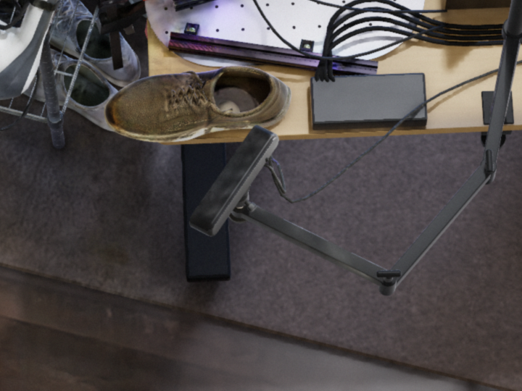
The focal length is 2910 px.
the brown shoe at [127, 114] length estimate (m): 0.29
